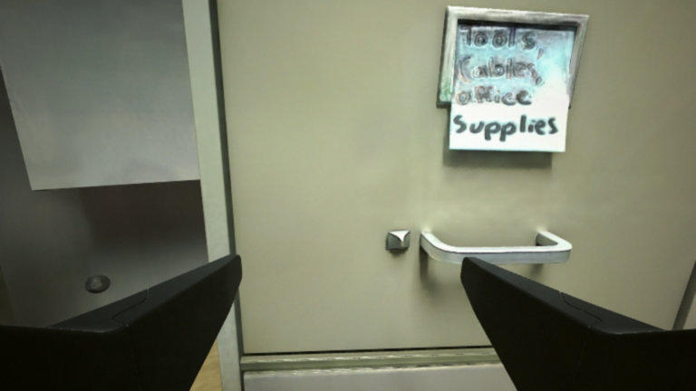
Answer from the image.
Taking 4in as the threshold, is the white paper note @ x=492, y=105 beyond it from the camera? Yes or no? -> Yes.
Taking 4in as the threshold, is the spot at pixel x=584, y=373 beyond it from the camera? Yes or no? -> No.
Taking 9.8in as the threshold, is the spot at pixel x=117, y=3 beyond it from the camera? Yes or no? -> Yes.
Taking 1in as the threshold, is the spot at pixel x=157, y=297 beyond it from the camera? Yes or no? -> Yes.
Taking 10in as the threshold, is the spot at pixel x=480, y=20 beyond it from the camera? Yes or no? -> No.
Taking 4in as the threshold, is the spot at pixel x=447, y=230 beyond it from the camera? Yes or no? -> Yes.
